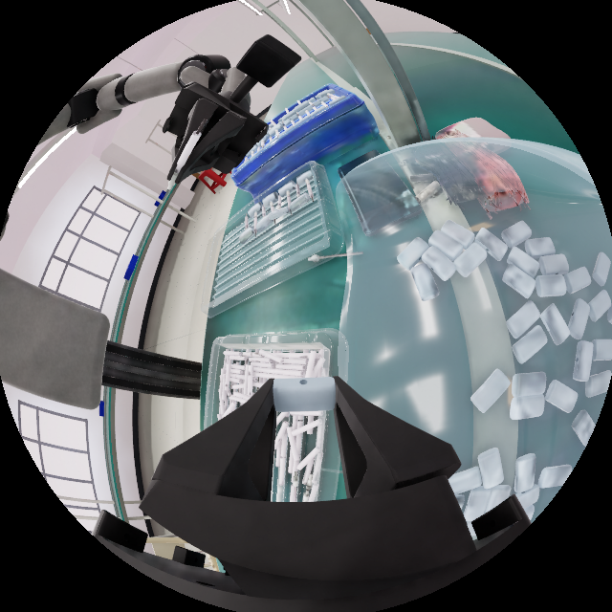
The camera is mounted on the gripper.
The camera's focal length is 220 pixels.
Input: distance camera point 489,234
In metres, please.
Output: I'd estimate 0.141m.
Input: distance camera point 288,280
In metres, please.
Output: I'd estimate 0.290m.
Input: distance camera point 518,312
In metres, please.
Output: I'd estimate 0.115m.
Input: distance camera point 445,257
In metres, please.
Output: I'd estimate 0.163m.
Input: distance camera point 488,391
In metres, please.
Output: I'd estimate 0.111m.
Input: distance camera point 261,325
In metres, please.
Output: I'd estimate 0.294m.
